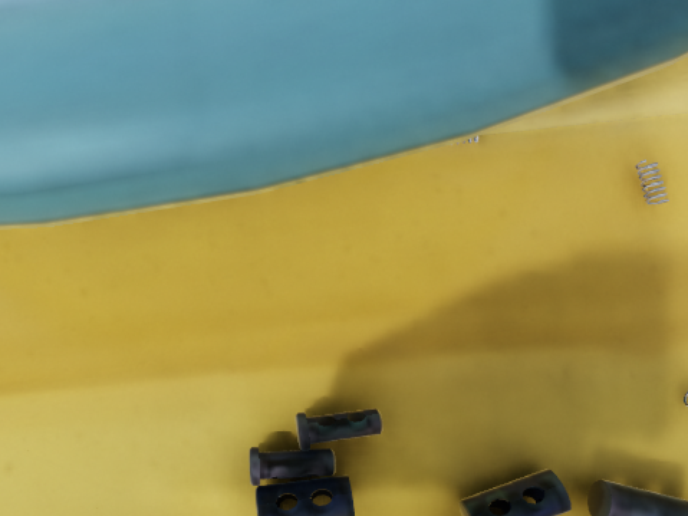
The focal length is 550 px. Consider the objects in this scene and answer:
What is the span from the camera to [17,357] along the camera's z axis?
11.0cm

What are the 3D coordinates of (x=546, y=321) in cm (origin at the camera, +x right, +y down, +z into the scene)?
(4.2, 1.3, 12.1)

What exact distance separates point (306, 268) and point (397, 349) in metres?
0.026

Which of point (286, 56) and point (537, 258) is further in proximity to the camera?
point (537, 258)

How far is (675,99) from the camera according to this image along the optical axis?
136 millimetres

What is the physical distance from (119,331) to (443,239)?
0.073 m

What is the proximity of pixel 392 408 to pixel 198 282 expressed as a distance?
0.161ft

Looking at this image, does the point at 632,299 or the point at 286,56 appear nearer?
the point at 286,56

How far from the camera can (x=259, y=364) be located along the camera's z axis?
0.375ft

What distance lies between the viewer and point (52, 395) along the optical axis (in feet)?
0.357

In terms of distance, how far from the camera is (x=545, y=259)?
12.5 cm

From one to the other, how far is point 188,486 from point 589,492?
7.9 centimetres

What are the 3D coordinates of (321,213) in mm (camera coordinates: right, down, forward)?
(-6, -10, 123)

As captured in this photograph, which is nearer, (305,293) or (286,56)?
(286,56)

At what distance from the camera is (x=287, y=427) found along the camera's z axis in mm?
112

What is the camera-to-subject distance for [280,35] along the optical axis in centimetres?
3.3

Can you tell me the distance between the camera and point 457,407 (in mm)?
116
